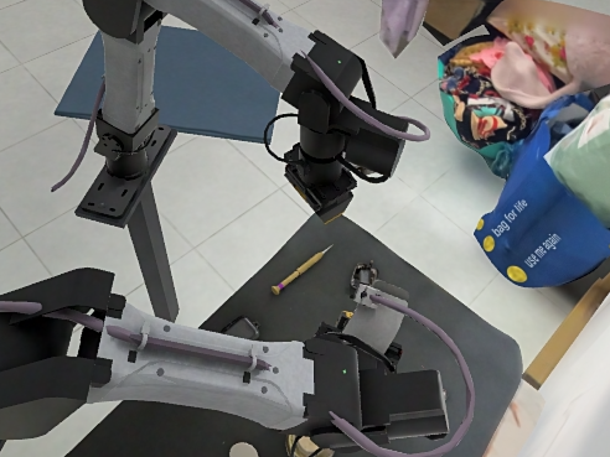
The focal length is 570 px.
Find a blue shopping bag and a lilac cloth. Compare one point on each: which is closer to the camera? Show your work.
Blue shopping bag: pixel (554, 217), depth ≈ 145.4 cm
Lilac cloth: pixel (409, 0), depth ≈ 237.7 cm
Depths: 145.4 < 237.7
Closer to the camera: blue shopping bag
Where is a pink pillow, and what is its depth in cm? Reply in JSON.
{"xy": [539, 53], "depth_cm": 160.1}
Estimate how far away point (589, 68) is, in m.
1.417
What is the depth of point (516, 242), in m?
1.560
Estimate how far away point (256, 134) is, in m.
1.820
